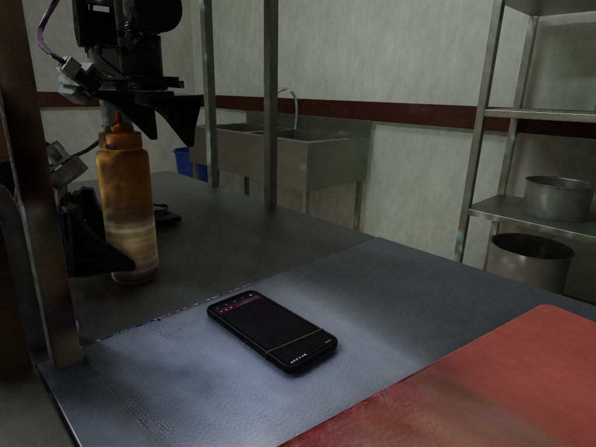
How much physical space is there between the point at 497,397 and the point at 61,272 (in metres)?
0.433

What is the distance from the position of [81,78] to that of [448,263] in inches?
24.53

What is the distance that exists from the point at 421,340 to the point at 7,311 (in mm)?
436

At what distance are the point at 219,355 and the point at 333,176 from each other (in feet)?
7.242

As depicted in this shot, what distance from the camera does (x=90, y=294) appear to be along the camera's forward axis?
0.576m

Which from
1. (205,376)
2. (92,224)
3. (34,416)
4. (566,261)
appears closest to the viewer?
(34,416)

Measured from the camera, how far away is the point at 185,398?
0.384 meters

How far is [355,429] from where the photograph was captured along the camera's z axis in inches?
12.91

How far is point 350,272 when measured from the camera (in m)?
0.661

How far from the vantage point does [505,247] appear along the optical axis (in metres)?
2.106

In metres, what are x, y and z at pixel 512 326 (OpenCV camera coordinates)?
(0.257, 0.124, 0.480)

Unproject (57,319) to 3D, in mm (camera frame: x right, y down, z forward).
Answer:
(-243, 97, 406)

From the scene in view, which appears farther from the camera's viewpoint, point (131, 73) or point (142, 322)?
point (131, 73)

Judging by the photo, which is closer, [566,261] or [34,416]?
[34,416]

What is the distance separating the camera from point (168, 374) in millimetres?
415

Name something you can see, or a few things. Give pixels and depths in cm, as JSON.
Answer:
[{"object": "black smartphone", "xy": [297, 350], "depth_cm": 44.1}, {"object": "squeeze bottle", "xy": [126, 227], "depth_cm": 57.4}]

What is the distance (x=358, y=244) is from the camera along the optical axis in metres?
0.784

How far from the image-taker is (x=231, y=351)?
45.5cm
